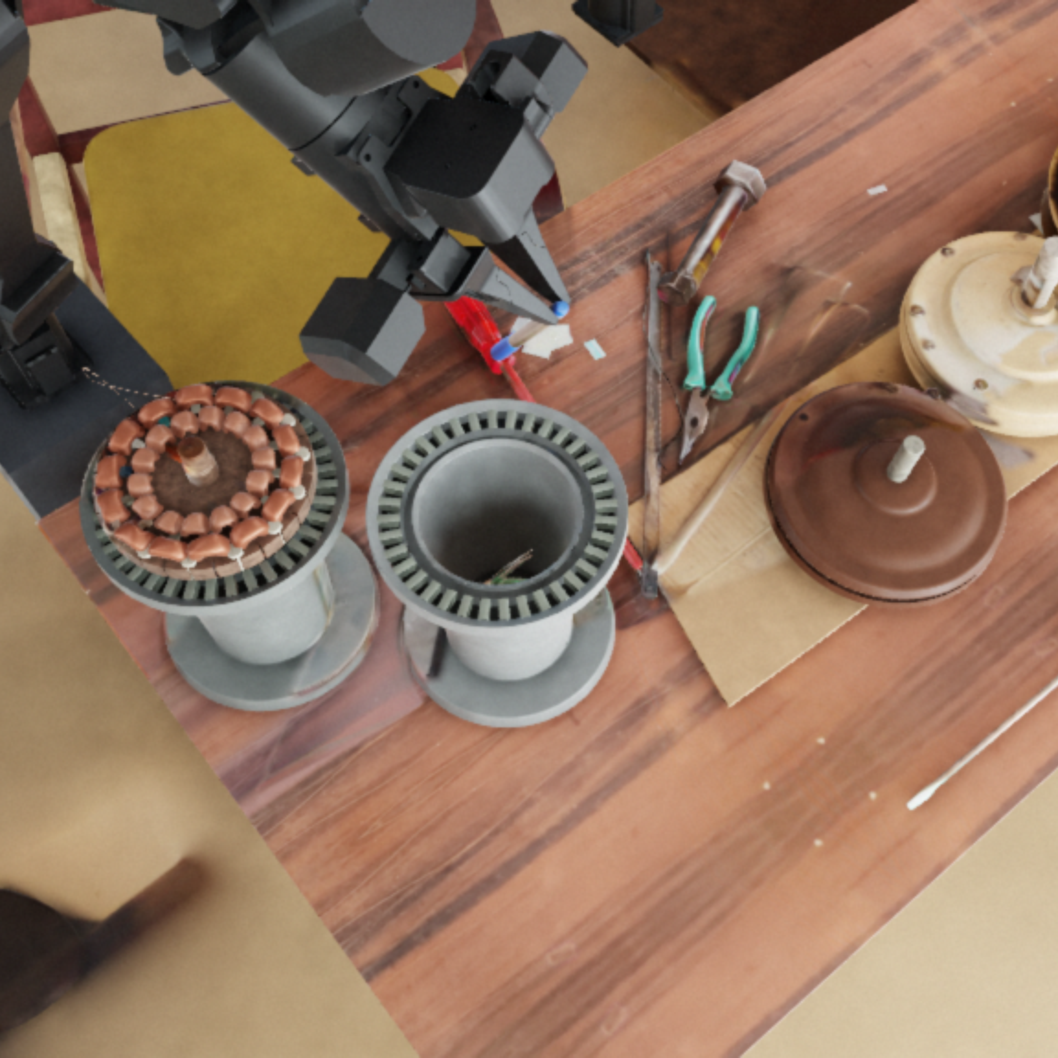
For the copper wound armature, the width is 12.6 cm.
The z-distance from the camera to the brown motor cover is 93.3 cm.
The real-world width of the brown motor cover is close to 18.0 cm.
Straight-line distance, the grey wire spool stand at pixel 465,491 to the cream fan motor housing at pixel 1016,346: 44.6 cm.
The z-distance from the camera to the grey wire spool stand at pixel 465,491 is 83.4 cm.
